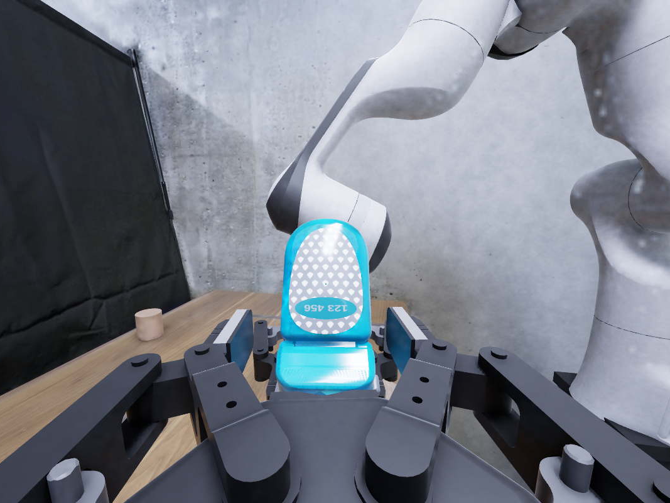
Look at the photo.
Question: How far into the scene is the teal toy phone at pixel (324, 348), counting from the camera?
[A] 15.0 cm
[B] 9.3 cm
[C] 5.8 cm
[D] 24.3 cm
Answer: [A] 15.0 cm

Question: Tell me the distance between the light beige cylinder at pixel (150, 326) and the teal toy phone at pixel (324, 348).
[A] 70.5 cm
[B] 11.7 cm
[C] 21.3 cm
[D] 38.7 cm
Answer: [A] 70.5 cm

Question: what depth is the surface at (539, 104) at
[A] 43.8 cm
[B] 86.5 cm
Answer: [B] 86.5 cm

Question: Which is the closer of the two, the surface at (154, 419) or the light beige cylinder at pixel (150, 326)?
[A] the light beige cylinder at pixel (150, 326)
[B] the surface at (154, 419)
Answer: [B] the surface at (154, 419)

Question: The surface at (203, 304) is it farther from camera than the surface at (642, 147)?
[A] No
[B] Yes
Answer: [B] Yes

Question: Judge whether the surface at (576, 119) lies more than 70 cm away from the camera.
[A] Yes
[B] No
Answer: [A] Yes

